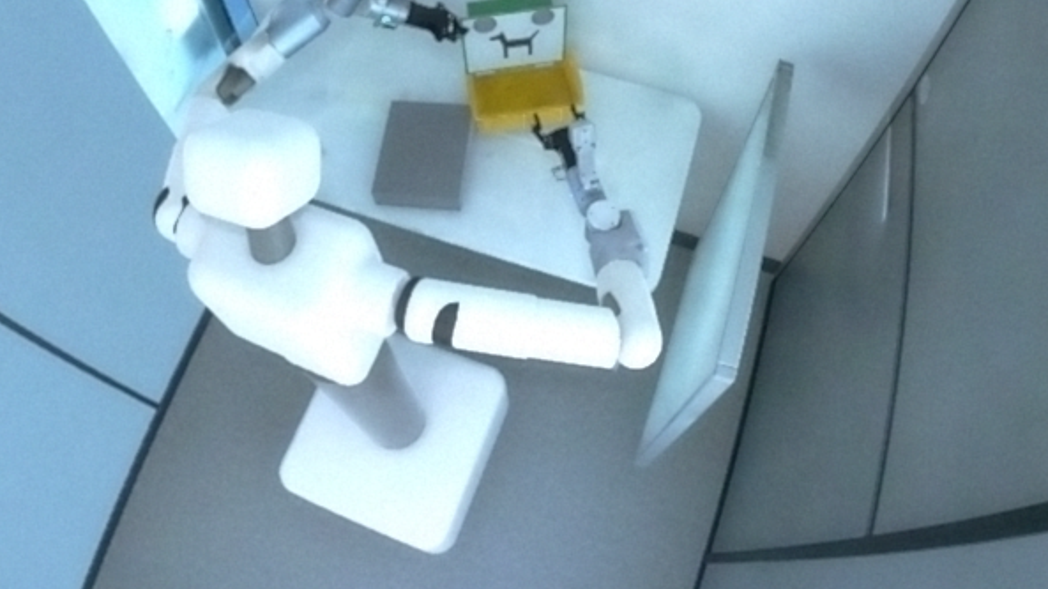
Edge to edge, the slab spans 0.20 m.
